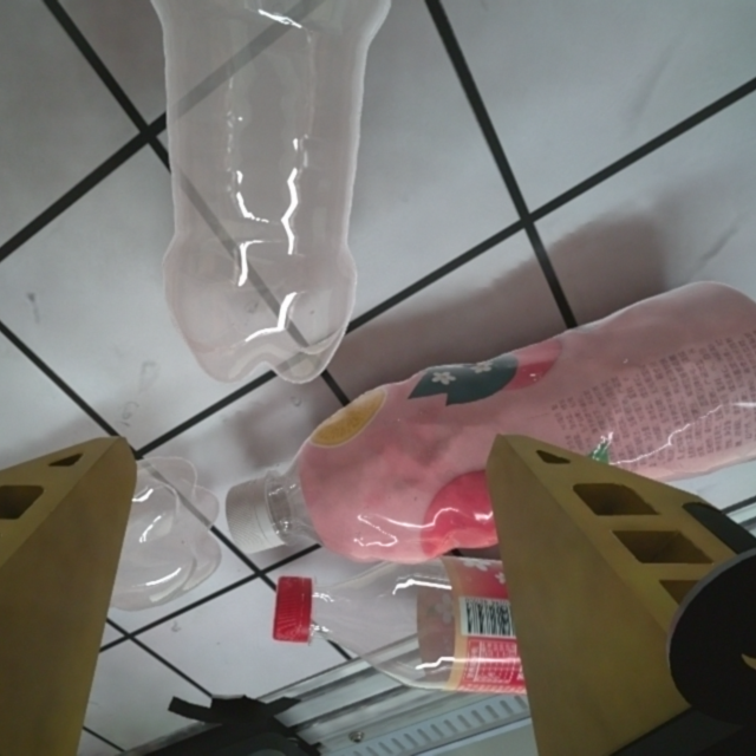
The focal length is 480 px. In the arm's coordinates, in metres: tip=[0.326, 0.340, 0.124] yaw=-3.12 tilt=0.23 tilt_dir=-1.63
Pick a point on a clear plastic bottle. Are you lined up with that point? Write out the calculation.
Clear plastic bottle: at (280, 70)
Where the gripper would land: (306, 367)
Offset right in the image ≈ -0.005 m
Offset up in the image ≈ 0.077 m
Image right, in the arm's axes = (cos(yaw), sin(yaw)) = (cos(-3.12), sin(-3.12)) = (-1.000, -0.022)
Image up, in the arm's axes = (-sin(yaw), cos(yaw)) = (0.022, -1.000)
Move = offset right × image right + offset up × image up = -0.005 × (-1.000, -0.022) + 0.077 × (0.022, -1.000) = (0.007, -0.077) m
Target = tip + move = (0.326, 0.340) + (0.007, -0.077) = (0.333, 0.263) m
Distance to move = √(0.007² + (-0.077)²) = 0.077 m
Lined up (within 0.02 m)? 0.077 ≥ 0.02, so no
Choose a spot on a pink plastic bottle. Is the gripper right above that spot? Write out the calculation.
Pink plastic bottle: at (646, 362)
Where the gripper would land: (306, 367)
Offset right in the image ≈ 0.107 m
Offset up in the image ≈ 0.000 m
Image right, in the arm's axes = (cos(yaw), sin(yaw)) = (cos(-3.12), sin(-3.12)) = (-1.000, -0.022)
Image up, in the arm's axes = (-sin(yaw), cos(yaw)) = (0.022, -1.000)
Move = offset right × image right + offset up × image up = 0.107 × (-1.000, -0.022) + 0.000 × (0.022, -1.000) = (-0.107, -0.002) m
Target = tip + move = (0.326, 0.340) + (-0.107, -0.002) = (0.219, 0.338) m
Distance to move = √((-0.107)² + (-0.002)²) = 0.107 m
Lined up (within 0.02 m)? 0.107 ≥ 0.02, so no
